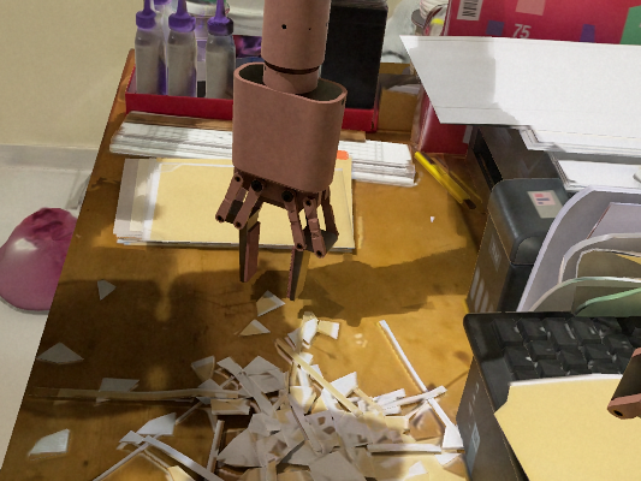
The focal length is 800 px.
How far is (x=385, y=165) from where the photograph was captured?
95.5 cm

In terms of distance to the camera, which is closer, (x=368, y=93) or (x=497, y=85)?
(x=497, y=85)

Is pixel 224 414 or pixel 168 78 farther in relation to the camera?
pixel 168 78

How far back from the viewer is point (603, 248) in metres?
0.550

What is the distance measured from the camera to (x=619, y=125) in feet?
2.390

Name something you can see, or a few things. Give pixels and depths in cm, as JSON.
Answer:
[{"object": "paper offcut", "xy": [263, 304], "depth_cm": 73.6}, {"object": "white paper", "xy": [535, 143], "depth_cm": 68.9}, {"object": "white card", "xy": [624, 93], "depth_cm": 79.3}]

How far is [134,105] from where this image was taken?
3.296 feet

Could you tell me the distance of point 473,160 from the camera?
0.965m

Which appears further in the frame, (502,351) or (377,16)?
(377,16)

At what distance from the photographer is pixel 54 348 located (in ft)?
2.178

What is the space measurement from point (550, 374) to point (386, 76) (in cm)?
60.3

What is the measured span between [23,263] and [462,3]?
1.262m

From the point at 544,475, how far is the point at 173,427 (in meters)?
0.290

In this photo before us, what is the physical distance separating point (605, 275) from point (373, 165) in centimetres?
42.9

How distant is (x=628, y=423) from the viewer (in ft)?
1.554

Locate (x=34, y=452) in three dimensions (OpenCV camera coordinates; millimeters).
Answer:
(-207, 154, 576)

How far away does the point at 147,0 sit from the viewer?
951 mm

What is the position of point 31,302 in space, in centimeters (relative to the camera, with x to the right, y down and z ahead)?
(-63.6, 13.7, 175.2)
